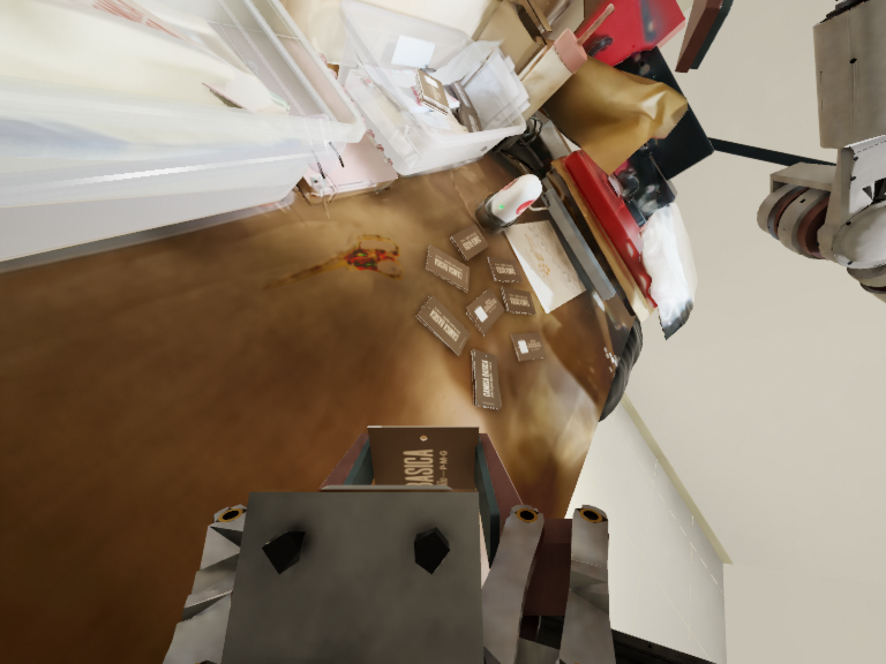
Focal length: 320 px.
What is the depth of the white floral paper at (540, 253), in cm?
75.5
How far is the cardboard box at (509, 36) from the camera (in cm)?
64.5
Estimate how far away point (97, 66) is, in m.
0.21
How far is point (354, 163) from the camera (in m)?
0.45
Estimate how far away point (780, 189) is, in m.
0.39
